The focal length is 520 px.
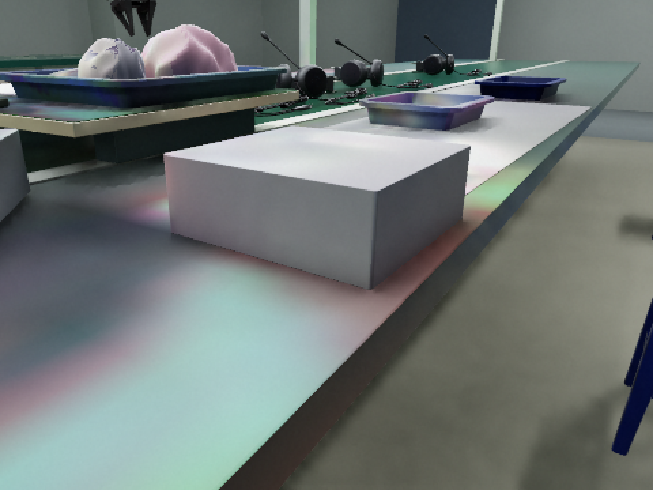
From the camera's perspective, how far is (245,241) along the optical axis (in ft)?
1.13

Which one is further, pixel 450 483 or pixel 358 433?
pixel 358 433

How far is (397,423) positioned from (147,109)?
0.95 metres

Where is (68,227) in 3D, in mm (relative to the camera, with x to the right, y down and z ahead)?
(-200, -13, 391)

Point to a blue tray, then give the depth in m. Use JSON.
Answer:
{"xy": [86, 93], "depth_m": 0.603}

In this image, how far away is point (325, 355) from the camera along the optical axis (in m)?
0.24

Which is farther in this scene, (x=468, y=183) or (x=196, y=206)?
(x=468, y=183)

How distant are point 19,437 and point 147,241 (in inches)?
7.83

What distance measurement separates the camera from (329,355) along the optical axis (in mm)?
239

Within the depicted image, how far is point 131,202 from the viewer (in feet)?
1.50

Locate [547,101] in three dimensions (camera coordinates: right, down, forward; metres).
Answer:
(0.520, -0.339, 1.255)

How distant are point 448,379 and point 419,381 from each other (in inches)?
3.15

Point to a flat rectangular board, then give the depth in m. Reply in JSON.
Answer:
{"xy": [53, 117], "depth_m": 0.510}

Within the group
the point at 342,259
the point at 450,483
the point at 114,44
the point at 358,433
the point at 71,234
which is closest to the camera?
the point at 342,259

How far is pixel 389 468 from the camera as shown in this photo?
1.11 metres

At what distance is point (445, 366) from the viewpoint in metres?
1.46

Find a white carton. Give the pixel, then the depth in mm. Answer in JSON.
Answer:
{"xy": [238, 189], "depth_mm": 332}

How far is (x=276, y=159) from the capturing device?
1.142ft

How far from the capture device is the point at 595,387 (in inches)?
55.09

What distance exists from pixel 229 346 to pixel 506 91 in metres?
1.22
